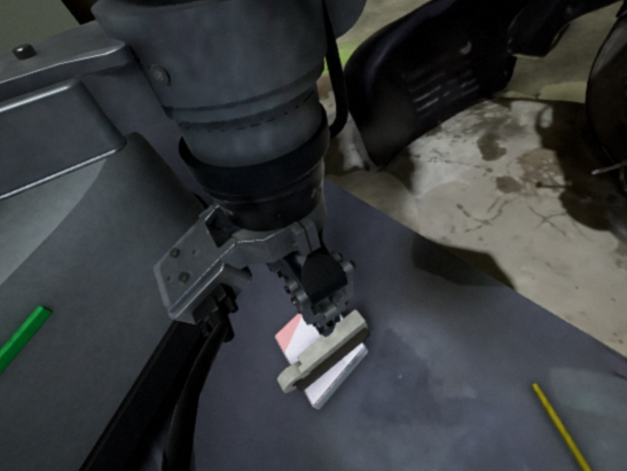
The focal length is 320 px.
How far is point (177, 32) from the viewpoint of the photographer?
0.09 metres

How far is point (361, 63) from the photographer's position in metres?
0.50

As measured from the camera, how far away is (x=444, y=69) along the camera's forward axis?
0.66m

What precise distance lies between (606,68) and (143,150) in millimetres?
629

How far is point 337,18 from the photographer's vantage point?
12.0cm

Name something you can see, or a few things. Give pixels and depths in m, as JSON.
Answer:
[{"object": "black curved panel", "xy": [421, 79], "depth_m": 0.646}]

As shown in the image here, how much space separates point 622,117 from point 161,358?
709mm

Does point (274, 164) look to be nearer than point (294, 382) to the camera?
Yes

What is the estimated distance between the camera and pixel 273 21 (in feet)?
0.30

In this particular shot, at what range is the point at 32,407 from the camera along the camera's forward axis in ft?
0.83

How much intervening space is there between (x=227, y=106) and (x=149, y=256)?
0.26 metres

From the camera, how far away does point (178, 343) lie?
1.183ft

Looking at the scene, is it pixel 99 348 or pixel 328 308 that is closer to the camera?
pixel 328 308

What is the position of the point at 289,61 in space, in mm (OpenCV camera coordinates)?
(-7, -55, 100)

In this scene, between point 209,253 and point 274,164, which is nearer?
point 274,164

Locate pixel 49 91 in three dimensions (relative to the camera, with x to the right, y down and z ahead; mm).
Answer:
(-71, -39, 89)

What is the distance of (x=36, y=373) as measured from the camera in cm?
25.1

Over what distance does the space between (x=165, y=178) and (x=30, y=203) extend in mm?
119
